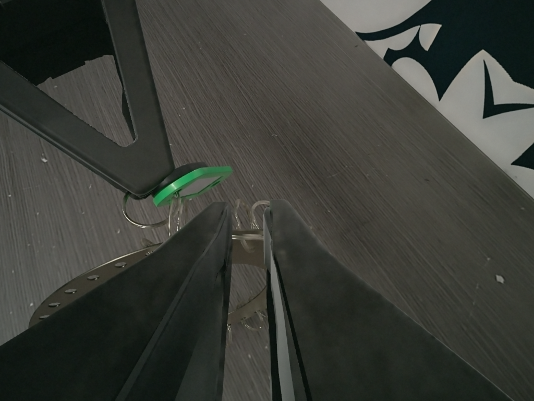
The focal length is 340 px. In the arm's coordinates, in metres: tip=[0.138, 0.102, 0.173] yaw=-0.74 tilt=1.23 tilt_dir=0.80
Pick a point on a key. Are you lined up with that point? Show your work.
Key: pixel (192, 187)
Where the gripper would land if it went straight down: (241, 361)
Error right in the picture ≈ -0.022 m
Error up in the picture ≈ 0.034 m
Picture right, in the arm's axes = (cos(yaw), sin(yaw)) = (cos(-0.74), sin(-0.74)) = (0.738, -0.674)
Picture up, in the arm's axes = (-sin(yaw), cos(yaw)) = (0.674, 0.738)
Move = error right × picture right + error up × picture up = -0.022 × (0.738, -0.674) + 0.034 × (0.674, 0.738) = (0.007, 0.040) m
Goal = tip + move = (0.138, 0.102) + (0.007, 0.040) = (0.145, 0.142) m
Length of the move = √(0.007² + 0.040²) = 0.041 m
Lined up (within 0.02 m)? 0.041 ≥ 0.02, so no
